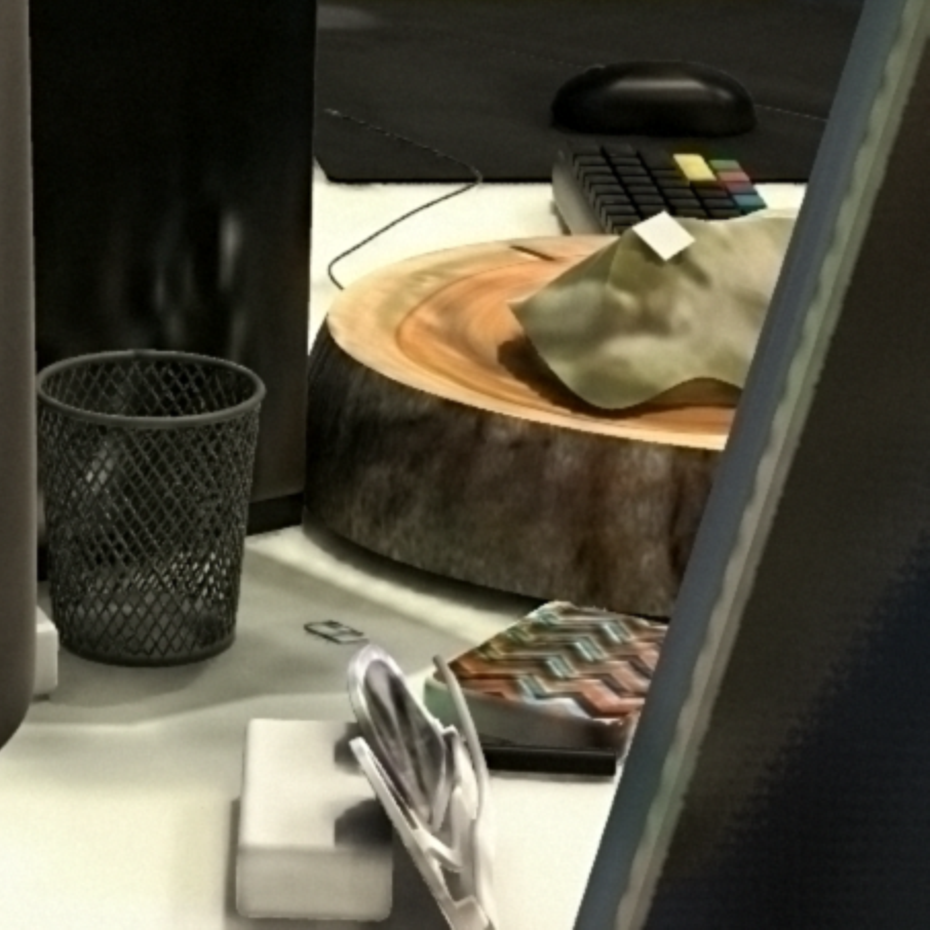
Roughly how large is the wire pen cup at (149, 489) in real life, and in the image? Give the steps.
Physical span ≈ 12.6 cm
Edge pixels: (149, 351), (149, 666)
Apparent span = 666 - 351 = 315 px
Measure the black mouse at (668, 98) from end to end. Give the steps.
Physical span ≈ 10.9 cm
Edge pixels: (556, 94), (753, 101)
Apparent span = √((753 - 556)² + (101 - 94)²) = 197 px
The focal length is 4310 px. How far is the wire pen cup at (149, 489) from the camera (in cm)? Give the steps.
Depth = focal length × physical span / apparent span = 4310 × 12.6 / 315 = 172.4 cm
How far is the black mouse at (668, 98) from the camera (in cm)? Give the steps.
Depth = focal length × physical span / apparent span = 4310 × 10.9 / 197 = 238.5 cm
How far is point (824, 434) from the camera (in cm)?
91.7
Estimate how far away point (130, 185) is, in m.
1.666
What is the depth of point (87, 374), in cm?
167.6
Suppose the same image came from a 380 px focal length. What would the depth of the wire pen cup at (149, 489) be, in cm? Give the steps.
Depth = focal length × physical span / apparent span = 380 × 12.6 / 315 = 15.2 cm
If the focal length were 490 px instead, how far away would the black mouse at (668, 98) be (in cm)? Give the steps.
Depth = focal length × physical span / apparent span = 490 × 10.9 / 197 = 27.1 cm
